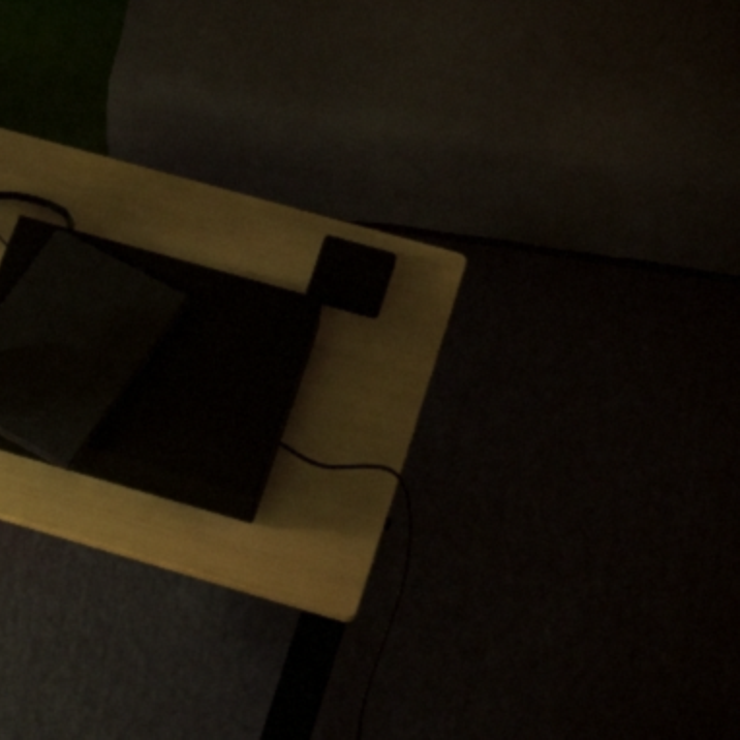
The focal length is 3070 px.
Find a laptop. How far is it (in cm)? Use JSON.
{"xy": [88, 316], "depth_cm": 454.9}
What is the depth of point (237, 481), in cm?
442.5
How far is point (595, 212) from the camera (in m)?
5.341
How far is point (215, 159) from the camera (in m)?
5.421
